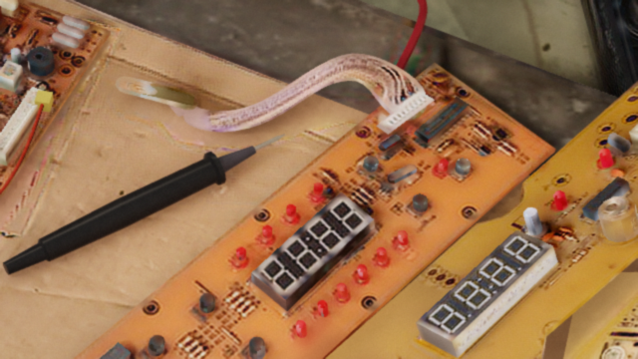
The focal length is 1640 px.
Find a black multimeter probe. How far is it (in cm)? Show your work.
Position in the image: (216, 170)
Edges: (3, 263), (280, 138)
Apparent size = sqrt((280 - 3)^2 + (263 - 138)^2) = 304 px
True size: about 12.2 cm
Distance from the camera = focal length * true size / apparent size = 1640 * 12.2 / 304 = 65.8 cm
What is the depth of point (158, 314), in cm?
60.7
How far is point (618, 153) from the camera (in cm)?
62.7
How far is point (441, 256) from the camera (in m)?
0.617
